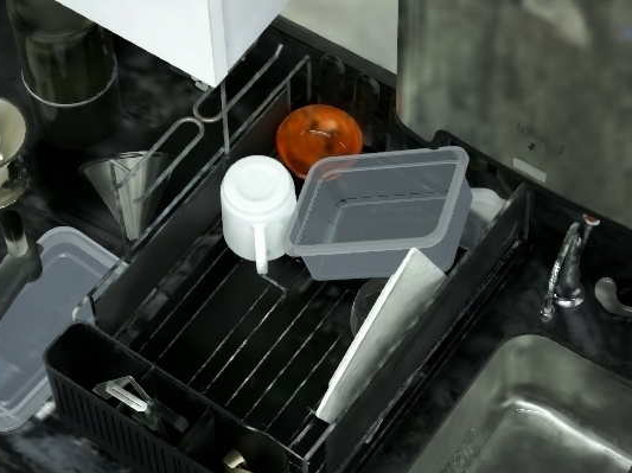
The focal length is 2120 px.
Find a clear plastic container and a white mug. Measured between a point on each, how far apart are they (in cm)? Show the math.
Clear plastic container: pixel (349, 240), depth ≈ 220.0 cm
White mug: pixel (268, 208), depth ≈ 213.9 cm
Offset across the image ≈ 9.0 cm
Depth offset = 220.0 - 213.9 = 6.1 cm
Straight-line distance = sqrt(offset across the image^2 + depth offset^2) = sqrt(9.0^2 + 6.1^2) = 10.9 cm
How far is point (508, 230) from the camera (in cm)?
216.9
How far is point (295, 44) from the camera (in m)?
2.335
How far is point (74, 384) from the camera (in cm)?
202.8
